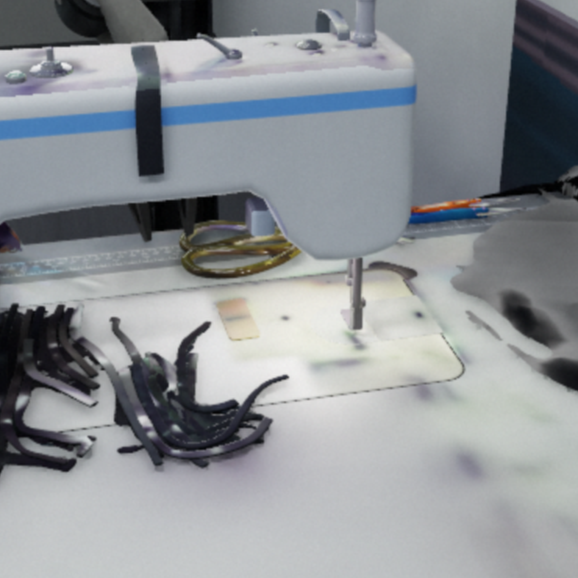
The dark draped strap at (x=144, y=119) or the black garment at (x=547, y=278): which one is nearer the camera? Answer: The dark draped strap.
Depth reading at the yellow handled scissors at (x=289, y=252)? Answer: 95.7 cm.
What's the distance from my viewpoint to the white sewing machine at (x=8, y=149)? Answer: 68.6 cm.
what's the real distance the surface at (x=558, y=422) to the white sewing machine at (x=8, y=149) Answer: 39.4 cm.
